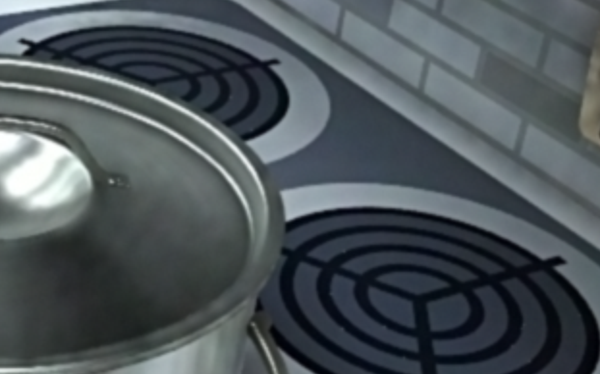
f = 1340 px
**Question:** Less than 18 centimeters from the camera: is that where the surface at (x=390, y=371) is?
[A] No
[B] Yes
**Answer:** [A]

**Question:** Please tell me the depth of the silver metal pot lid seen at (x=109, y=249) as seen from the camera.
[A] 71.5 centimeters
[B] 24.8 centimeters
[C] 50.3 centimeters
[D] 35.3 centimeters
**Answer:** [B]

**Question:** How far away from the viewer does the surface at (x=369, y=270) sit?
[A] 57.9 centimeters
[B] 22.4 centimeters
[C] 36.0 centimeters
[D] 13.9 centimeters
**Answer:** [C]

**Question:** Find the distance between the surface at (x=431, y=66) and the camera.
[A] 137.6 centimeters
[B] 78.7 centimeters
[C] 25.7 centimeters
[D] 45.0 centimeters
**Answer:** [D]

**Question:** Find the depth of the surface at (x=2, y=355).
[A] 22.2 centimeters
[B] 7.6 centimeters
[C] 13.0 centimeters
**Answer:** [A]

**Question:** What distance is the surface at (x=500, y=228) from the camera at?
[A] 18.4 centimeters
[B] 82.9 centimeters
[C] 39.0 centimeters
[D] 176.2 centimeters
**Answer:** [C]

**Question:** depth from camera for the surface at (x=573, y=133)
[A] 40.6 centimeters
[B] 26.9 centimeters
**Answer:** [A]

